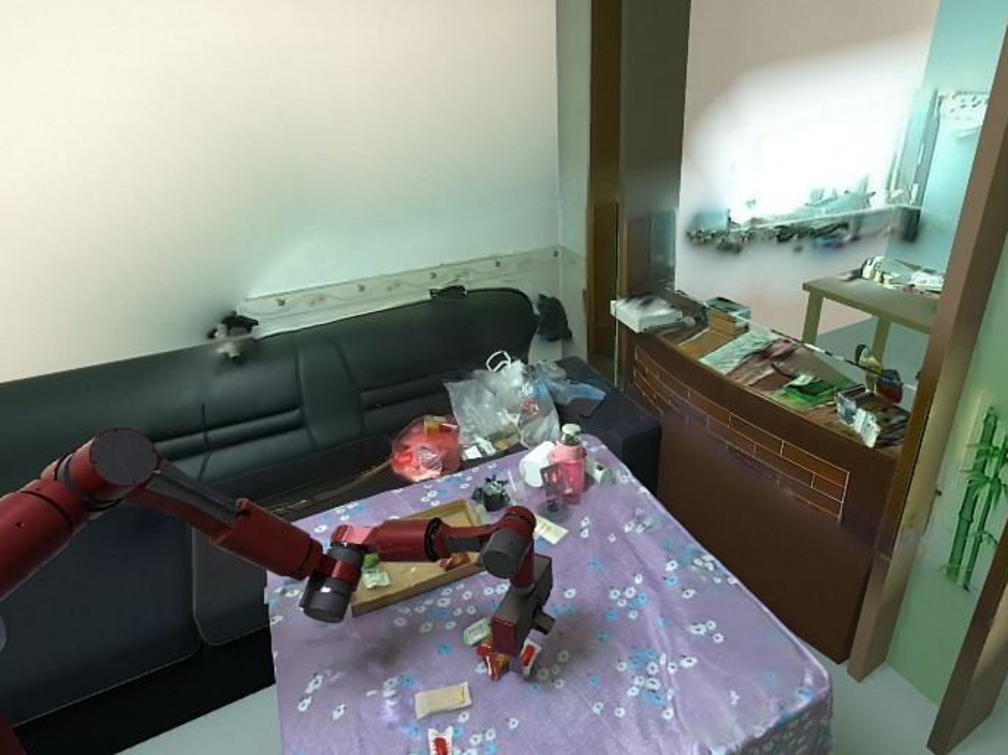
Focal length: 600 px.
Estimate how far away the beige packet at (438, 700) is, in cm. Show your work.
Physical size ≈ 9.2 cm
Opposite edges: (415, 706), (468, 693)
Size in the image = √((468 − 415)² + (706 − 693)²) = 55 px
Distance = focal length × physical size ÷ size in the image = 600 × 9.2 ÷ 55 = 100.4 cm
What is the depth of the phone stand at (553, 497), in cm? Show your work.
Physical size ≈ 14.5 cm
Opposite edges: (552, 521), (557, 462)
Size in the image = √((557 − 552)² + (521 − 462)²) = 59 px
Distance = focal length × physical size ÷ size in the image = 600 × 14.5 ÷ 59 = 147.5 cm
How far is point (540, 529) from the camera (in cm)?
141.6
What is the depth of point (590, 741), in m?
0.98
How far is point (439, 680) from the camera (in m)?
1.09
